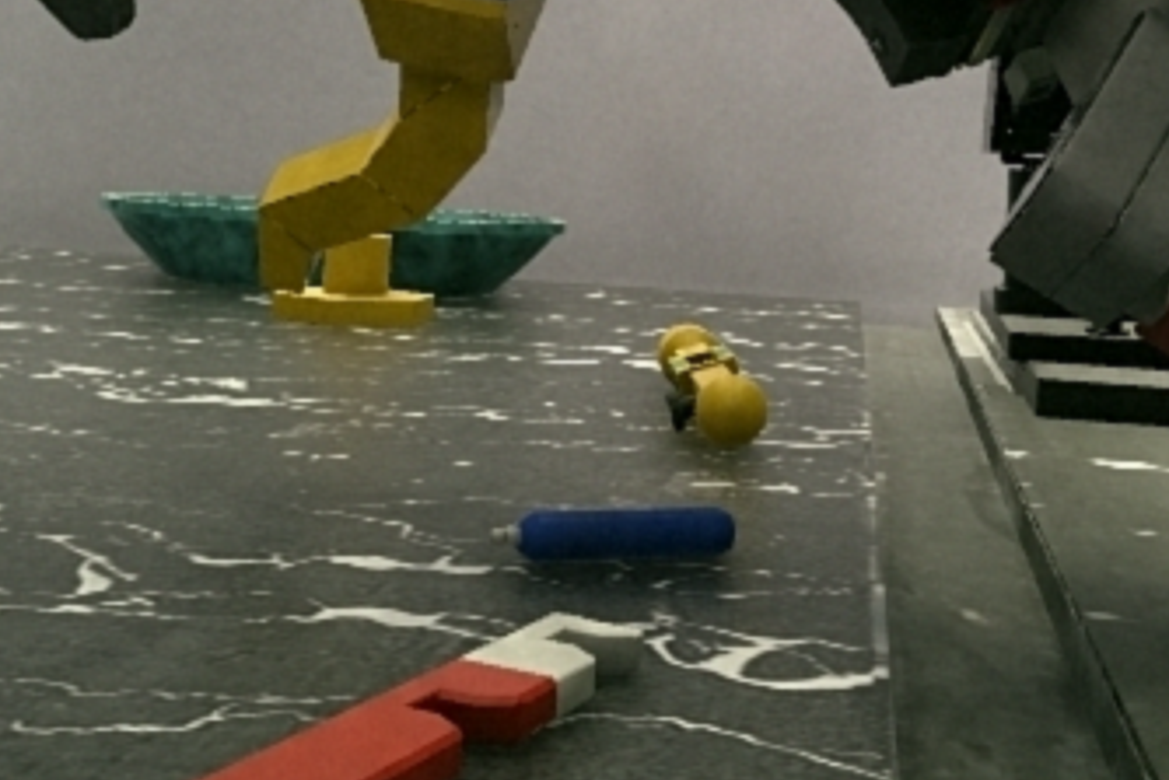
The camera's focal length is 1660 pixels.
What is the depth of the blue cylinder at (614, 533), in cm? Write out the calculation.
True size ≈ 4.5 cm
Edge pixels: (490, 538), (734, 530)
Apparent size = sqrt((734 - 490)^2 + (538 - 530)^2) = 244 px
Distance = focal length * true size / apparent size = 1660 * 4.5 / 244 = 30.6 cm
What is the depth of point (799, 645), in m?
0.256
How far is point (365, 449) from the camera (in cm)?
40.1
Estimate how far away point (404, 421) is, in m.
0.446
